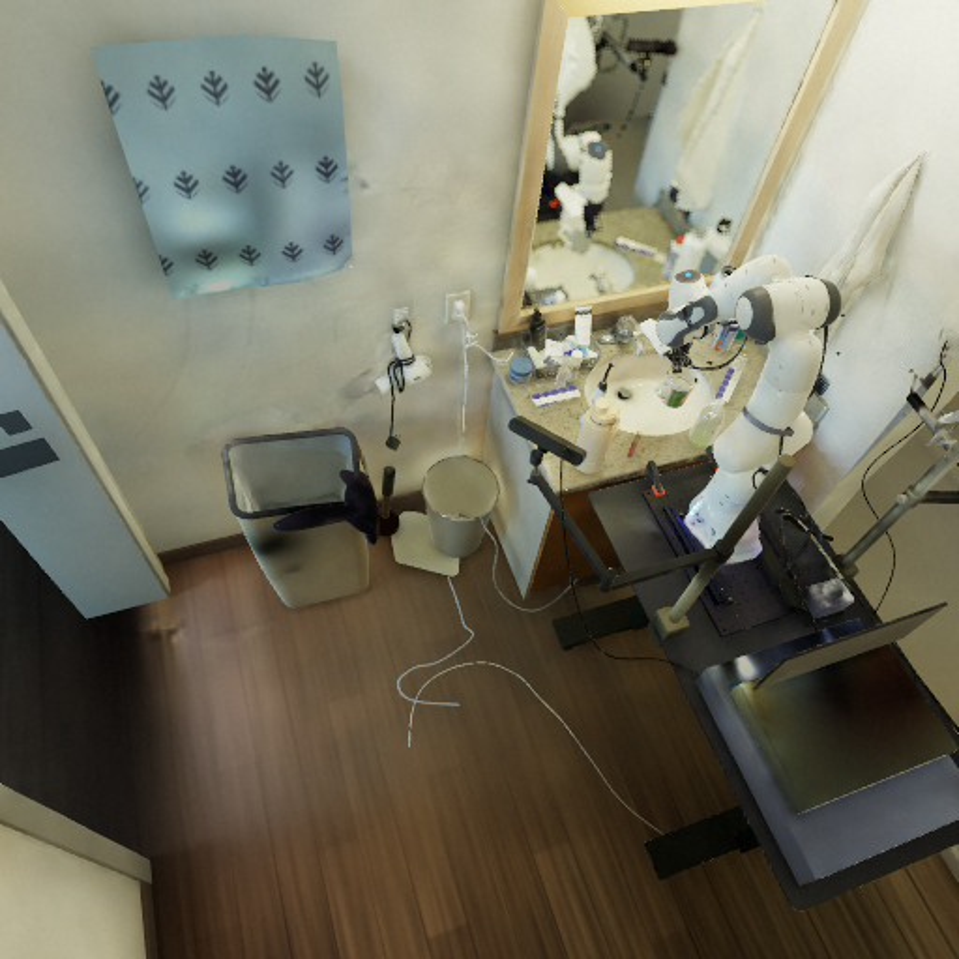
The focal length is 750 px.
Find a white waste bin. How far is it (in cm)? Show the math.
Pixel: (461, 495)
Endpoints: (455, 457), (472, 552)
Span in the image = sqrt((472 - 455)^2 + (552 - 457)^2) = 97 px
Actual span ≈ 37.2 cm
Distance from the camera = focal length * actual span / span in the image = 750 * 37.2 / 97 = 287.6 cm
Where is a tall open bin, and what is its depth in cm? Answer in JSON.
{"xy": [308, 482], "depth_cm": 260.0}
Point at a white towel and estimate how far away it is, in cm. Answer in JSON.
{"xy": [871, 225], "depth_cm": 188.9}
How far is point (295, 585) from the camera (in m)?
2.585
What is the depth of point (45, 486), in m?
2.049
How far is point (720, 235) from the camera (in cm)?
233.8
